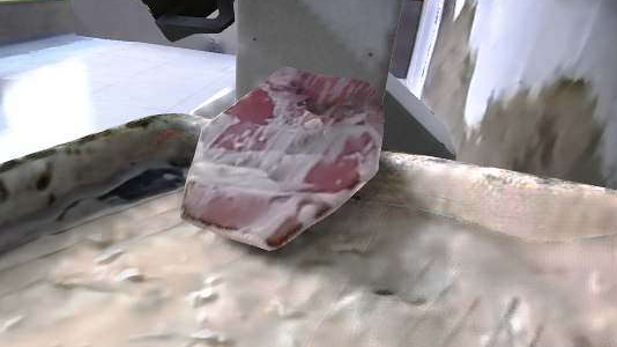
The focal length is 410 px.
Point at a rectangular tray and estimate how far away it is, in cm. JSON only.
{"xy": [483, 185], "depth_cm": 18.3}
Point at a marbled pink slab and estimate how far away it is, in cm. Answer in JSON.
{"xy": [287, 144], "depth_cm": 21.3}
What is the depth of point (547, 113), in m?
0.650
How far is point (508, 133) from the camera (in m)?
0.793
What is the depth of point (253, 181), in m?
0.200
